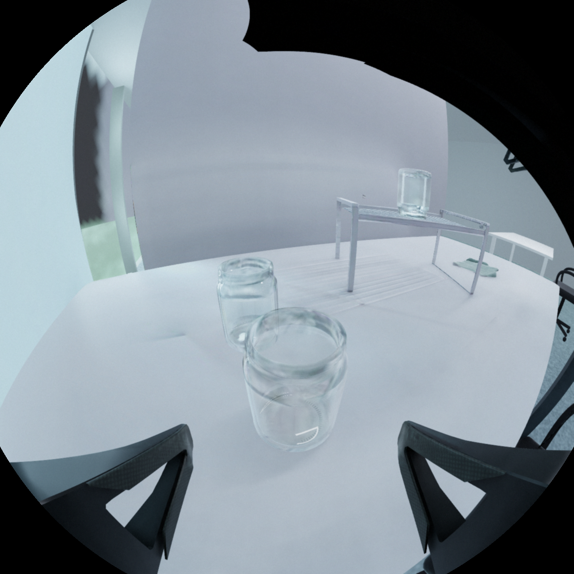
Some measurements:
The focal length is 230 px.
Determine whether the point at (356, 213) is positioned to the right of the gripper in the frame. yes
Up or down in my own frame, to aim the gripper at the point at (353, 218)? up
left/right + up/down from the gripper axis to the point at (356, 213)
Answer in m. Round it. right 0.12 m / up 0.16 m
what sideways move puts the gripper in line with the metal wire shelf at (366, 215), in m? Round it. right 0.14 m
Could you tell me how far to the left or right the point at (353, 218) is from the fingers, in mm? right 117 mm
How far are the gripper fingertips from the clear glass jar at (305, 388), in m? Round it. 0.05 m
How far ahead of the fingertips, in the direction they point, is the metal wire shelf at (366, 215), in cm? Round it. 33 cm
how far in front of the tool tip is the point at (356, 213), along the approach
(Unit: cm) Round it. 32 cm
